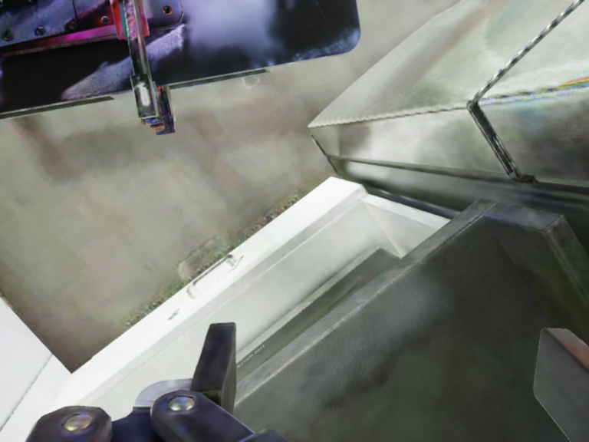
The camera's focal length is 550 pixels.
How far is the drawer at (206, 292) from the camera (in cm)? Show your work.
Physical span: about 68.1 cm
Edge pixels: (73, 394), (352, 181)
Span in pixels = sqrt((352 - 73)^2 + (394 - 181)^2) = 351 px
Distance from the camera = focal length * physical span / span in pixels = 550 * 68.1 / 351 = 106.7 cm
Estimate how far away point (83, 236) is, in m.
1.31
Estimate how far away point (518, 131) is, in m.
0.47
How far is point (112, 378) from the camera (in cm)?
99.6
